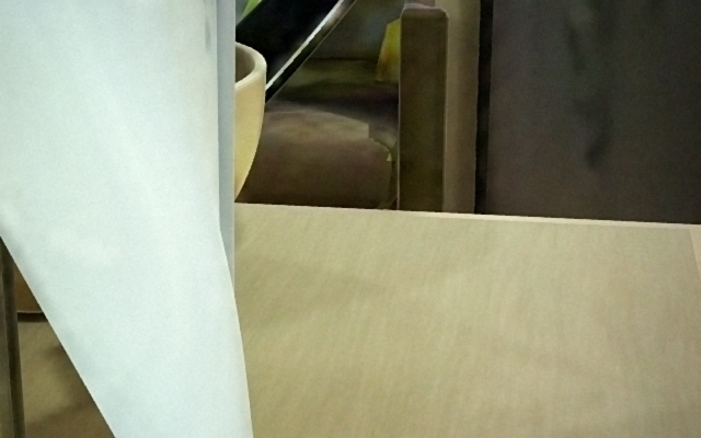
- the spot at pixel (196, 60) observed depth: 0.54 m
- real distance the spot at pixel (47, 262) to the spot at pixel (222, 354): 0.06 m
- estimated depth of the spot at pixel (83, 156): 0.48 m
